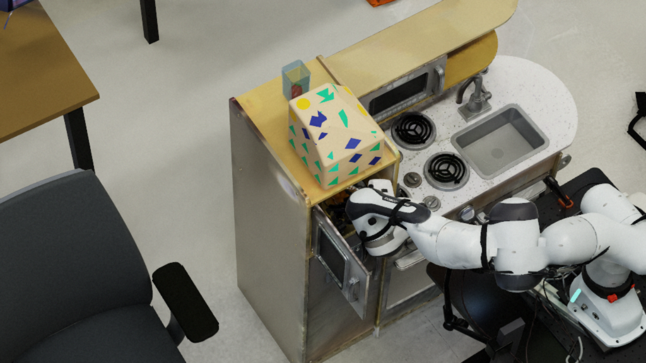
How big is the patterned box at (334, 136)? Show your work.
Actual size ≈ 25.1 cm
Edges: (303, 93), (360, 172)
Size in pixels = sqrt((360 - 303)^2 + (172 - 93)^2) = 97 px
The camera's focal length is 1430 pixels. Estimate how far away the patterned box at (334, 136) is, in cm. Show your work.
Depth = focal length * actual size / size in pixels = 1430 * 25.1 / 97 = 370.0 cm
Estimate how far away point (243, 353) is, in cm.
445.7
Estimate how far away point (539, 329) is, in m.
3.738
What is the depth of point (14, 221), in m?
3.601
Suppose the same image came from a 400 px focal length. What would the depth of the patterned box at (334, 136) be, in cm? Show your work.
Depth = focal length * actual size / size in pixels = 400 * 25.1 / 97 = 103.5 cm
